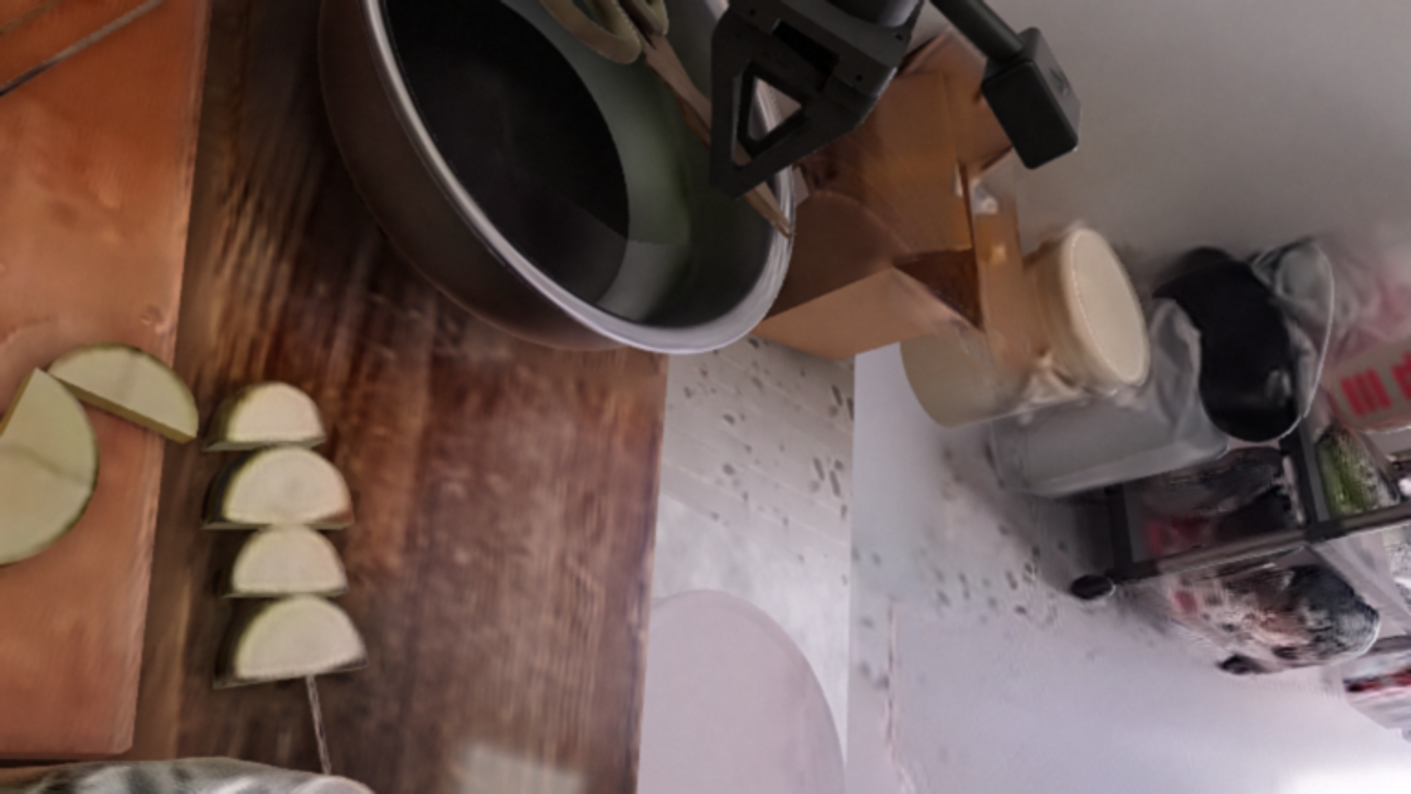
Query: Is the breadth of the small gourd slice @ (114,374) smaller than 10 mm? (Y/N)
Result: N
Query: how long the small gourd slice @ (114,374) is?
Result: 46 mm
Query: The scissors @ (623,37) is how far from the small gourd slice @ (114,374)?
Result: 232 mm
